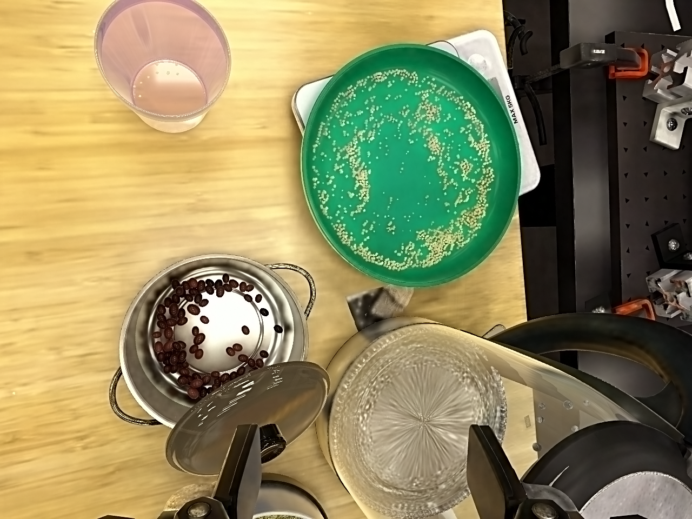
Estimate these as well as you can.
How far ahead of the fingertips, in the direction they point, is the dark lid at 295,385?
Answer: Roughly 13.9cm.
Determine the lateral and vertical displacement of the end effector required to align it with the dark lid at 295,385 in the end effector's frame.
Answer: Move the gripper 3.9cm left and 5.1cm down.
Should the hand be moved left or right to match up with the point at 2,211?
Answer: Left, as far as I can tell.
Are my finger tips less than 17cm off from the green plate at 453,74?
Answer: nope
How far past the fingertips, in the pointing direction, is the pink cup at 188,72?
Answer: About 22.8cm.
